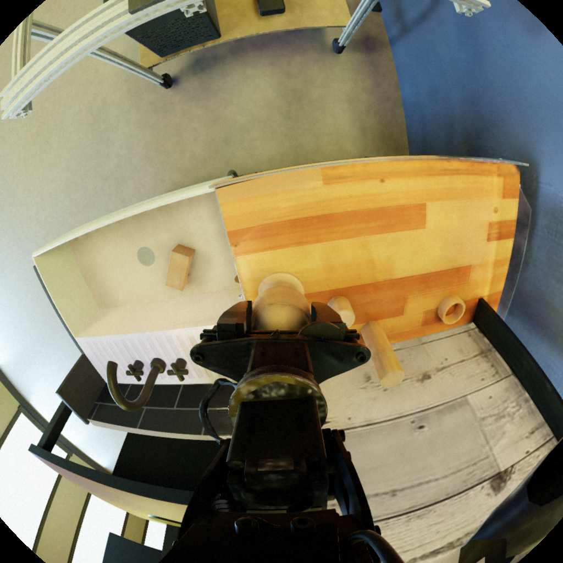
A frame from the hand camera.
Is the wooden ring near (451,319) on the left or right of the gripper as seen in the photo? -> right
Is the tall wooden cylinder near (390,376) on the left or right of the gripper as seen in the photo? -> right
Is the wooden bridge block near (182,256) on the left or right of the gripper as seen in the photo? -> left
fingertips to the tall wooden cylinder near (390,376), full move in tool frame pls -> right 116 mm, down 81 mm, forward 26 mm
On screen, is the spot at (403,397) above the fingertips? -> no
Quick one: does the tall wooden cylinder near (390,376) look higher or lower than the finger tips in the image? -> lower
